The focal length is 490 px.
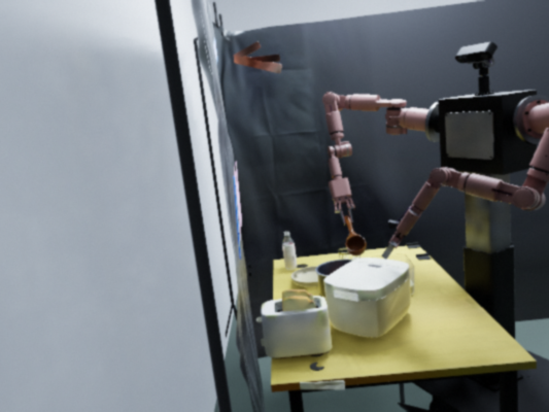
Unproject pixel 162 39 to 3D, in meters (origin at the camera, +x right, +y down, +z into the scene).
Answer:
(-0.159, -0.236, 0.694)

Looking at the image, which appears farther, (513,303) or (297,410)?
(513,303)

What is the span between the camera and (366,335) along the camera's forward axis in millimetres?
1686

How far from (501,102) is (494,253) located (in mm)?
579

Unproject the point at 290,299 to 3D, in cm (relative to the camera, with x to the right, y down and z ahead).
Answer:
(5.3, 30.1, 159.0)

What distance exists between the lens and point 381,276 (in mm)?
1724

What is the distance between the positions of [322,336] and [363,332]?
16.5 centimetres

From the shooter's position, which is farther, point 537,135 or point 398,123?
point 398,123

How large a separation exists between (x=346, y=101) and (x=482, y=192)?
916mm

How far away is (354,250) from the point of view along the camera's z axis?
207.9cm

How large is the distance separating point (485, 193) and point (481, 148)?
0.345m

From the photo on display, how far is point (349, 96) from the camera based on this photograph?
7.475 feet

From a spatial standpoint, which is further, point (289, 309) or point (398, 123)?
point (398, 123)

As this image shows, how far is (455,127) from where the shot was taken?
1895mm

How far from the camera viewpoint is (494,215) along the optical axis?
6.198ft

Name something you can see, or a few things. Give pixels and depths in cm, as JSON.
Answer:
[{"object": "bread slice", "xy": [298, 303], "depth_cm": 159.7}, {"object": "white rice cooker", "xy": [359, 290], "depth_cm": 164.1}, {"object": "bottle", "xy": [293, 265], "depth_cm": 244.1}, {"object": "brown wooden spoon", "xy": [358, 247], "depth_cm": 208.4}, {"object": "white toaster", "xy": [282, 335], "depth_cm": 159.8}]

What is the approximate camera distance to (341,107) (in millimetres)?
2315

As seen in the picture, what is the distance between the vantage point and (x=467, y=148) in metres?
1.868
